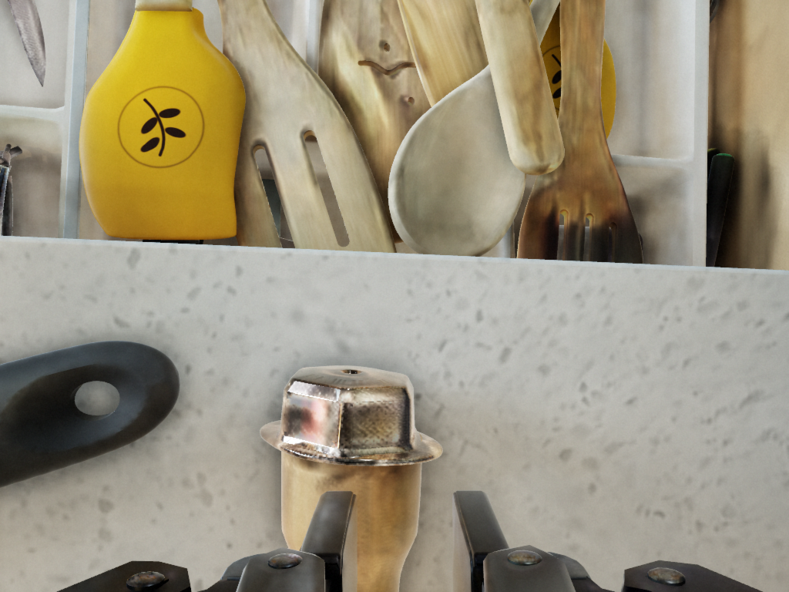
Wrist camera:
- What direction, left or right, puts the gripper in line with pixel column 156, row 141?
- left
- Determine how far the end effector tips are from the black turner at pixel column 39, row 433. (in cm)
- 8.6 centimetres
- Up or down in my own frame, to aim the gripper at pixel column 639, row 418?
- up
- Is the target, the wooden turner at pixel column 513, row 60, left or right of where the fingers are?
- right
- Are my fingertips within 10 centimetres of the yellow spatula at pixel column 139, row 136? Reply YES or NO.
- NO
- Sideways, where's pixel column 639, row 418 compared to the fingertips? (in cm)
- right 7.1 centimetres
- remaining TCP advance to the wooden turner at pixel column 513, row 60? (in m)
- 0.153 metres
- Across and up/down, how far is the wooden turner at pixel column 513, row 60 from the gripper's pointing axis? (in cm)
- right 4.8 centimetres, then up 14.5 centimetres
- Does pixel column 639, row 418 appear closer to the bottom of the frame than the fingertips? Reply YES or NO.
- NO
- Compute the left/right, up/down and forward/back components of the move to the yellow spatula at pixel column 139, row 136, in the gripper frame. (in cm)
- left 10.2 centimetres, then up 11.1 centimetres, then forward 13.7 centimetres
